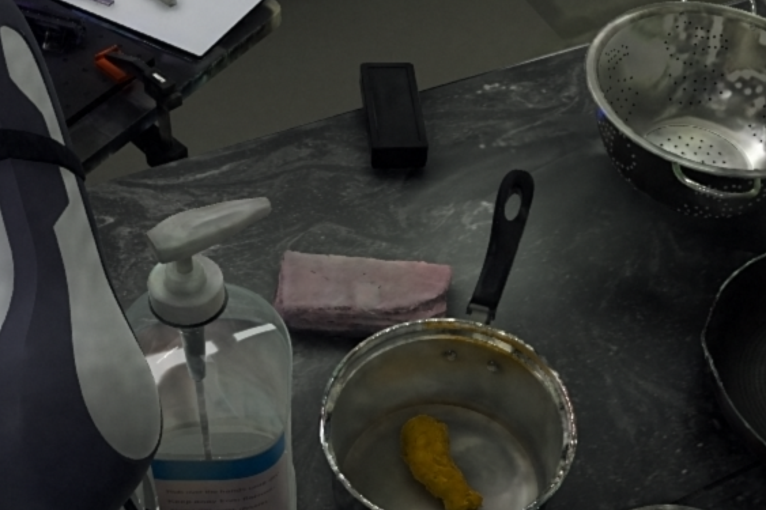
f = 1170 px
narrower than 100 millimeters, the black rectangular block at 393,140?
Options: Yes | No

Yes

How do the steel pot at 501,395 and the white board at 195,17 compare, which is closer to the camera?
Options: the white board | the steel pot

the steel pot

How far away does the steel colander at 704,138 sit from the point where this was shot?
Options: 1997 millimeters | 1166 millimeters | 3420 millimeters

1166 millimeters

